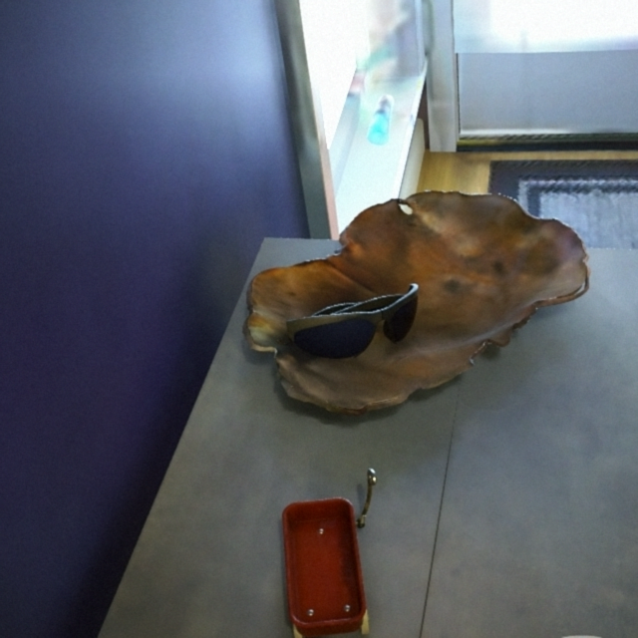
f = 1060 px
Let me check the distance from the red toy cart located at [327, 605] to the dark sunglasses located at [336, 328]. Give it in cm. Round it.
Approx. 24 cm.

Tell me how far into the scene the dark sunglasses located at [336, 328] sits, measured from the camera. Give it in cm. Round it.
Approx. 86 cm.

I'm wondering how far point [582, 481] is from point [411, 371]. Give it in cm. Round it.
Approx. 15 cm.

How far is the red toy cart located at [327, 605] from where the picture was taken (cm)? Round it.
Approx. 70 cm.

